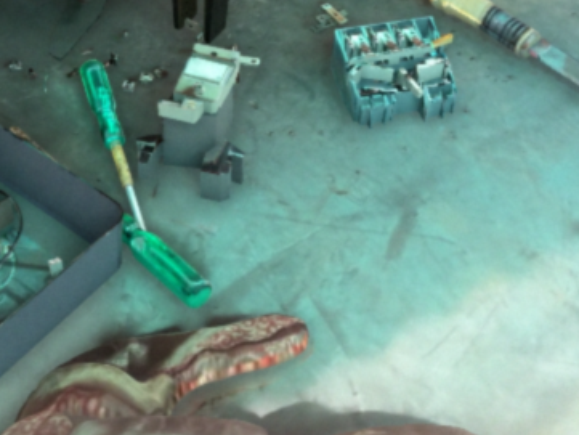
dist pixel (55, 203) to the green screwdriver at (190, 280): 12cm
pixel (454, 429)–pixel (368, 108) distance: 30cm
the green screwdriver at (190, 280) depth value: 71cm
